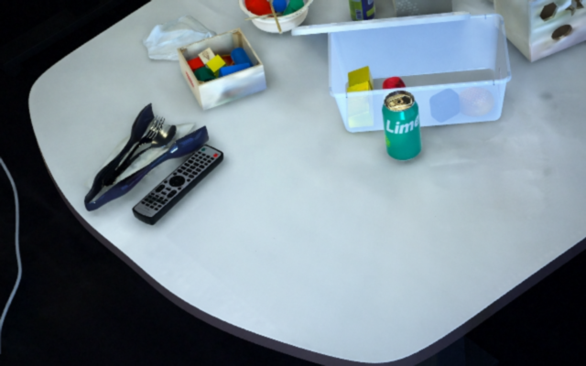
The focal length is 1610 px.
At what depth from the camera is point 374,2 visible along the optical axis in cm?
317.5

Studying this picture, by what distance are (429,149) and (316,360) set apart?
0.503 meters

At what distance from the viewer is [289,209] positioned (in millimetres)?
2827

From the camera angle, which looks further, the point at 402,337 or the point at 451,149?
the point at 451,149

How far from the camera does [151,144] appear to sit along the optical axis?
299.0cm

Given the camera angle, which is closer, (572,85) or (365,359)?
(365,359)

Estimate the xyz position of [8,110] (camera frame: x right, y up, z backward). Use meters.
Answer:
(-0.762, 0.195, -4.314)

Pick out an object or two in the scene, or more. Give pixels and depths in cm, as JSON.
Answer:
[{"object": "cutlery", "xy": [111, 179], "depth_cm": 293.0}, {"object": "green drink can", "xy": [403, 139], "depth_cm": 283.6}, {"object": "remote control", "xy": [175, 181], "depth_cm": 288.1}, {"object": "white lid", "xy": [397, 21], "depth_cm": 296.8}, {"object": "yellow block", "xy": [360, 75], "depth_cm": 301.7}]

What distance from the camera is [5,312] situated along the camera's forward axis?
3.732 metres

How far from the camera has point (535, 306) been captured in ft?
11.770

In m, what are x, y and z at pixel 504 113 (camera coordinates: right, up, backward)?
(0.386, 0.128, -2.943)

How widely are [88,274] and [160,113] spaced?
87.8 cm

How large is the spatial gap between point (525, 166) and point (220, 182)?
54.5 cm

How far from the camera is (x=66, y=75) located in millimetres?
3179

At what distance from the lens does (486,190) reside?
9.193ft

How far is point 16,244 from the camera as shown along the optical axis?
389.3 centimetres

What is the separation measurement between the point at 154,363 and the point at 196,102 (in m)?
0.781

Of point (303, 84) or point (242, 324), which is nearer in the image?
point (242, 324)
